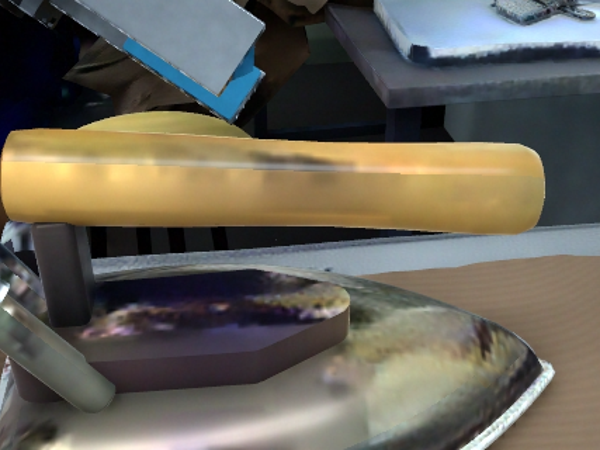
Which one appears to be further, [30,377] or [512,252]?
[512,252]

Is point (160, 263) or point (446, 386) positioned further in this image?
point (160, 263)

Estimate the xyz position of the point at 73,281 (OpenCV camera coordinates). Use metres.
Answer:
(-0.073, 0.018, 0.265)

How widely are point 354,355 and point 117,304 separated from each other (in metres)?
0.085

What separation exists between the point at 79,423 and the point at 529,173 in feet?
0.537

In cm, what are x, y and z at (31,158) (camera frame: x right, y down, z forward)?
(-8.1, -2.0, 24.6)

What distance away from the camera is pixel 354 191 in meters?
0.255

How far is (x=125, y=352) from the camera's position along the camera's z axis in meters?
0.263

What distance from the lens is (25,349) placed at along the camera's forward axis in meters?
0.246

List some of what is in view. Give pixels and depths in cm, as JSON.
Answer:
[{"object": "iron", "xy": [118, 342], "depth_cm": 26.8}]

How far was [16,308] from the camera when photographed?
0.803ft

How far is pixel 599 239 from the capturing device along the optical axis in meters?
0.421

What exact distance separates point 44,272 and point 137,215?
0.037 m

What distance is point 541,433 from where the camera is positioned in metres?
0.301

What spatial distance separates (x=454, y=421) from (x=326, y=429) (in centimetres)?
5.0

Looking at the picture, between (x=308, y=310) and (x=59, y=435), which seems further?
(x=308, y=310)

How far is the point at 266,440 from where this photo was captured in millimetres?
259

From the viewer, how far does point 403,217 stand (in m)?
0.261
